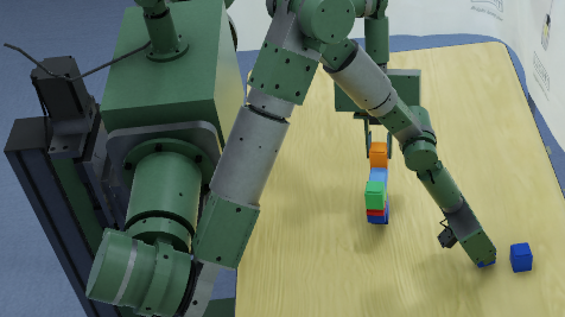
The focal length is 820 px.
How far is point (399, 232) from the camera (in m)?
1.53
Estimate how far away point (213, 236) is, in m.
1.02
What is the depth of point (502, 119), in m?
1.75
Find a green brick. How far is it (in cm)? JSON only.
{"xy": [378, 188], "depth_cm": 144.9}
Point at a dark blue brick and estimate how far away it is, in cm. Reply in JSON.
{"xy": [516, 259], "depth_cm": 141.7}
